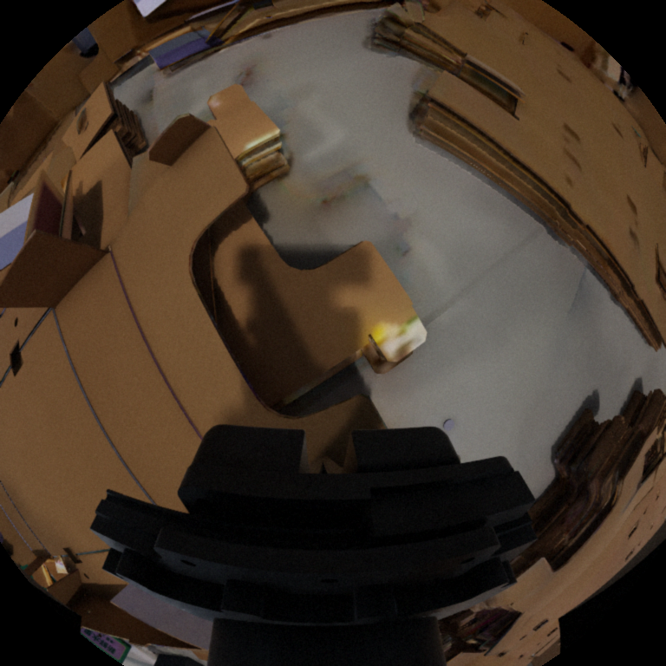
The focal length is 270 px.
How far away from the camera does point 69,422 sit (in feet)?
0.53

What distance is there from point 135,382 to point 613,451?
49.1 centimetres

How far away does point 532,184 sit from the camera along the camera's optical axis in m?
0.22

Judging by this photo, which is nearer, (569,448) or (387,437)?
(387,437)

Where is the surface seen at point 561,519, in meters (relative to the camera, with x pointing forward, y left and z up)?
(0.200, -0.296, -0.241)

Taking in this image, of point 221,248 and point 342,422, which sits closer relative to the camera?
point 342,422

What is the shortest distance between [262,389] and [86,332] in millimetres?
165

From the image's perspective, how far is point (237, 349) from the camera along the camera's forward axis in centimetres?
19.2

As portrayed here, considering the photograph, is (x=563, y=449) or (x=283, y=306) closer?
(x=283, y=306)

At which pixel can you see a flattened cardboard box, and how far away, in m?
[584,170], 0.206 m

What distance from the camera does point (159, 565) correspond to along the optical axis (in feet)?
0.09

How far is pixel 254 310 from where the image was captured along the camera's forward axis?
0.19 metres

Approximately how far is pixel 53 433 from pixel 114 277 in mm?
190

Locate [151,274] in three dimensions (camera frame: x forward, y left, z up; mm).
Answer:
(153, 124, 40)

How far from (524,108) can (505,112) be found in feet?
0.18

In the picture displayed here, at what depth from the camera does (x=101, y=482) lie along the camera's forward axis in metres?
0.17

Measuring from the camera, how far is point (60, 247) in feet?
0.36

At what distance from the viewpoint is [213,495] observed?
3.4 centimetres

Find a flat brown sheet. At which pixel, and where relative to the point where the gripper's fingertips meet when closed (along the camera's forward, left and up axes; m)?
[62, 231], offset (-0.023, 0.209, 0.157)
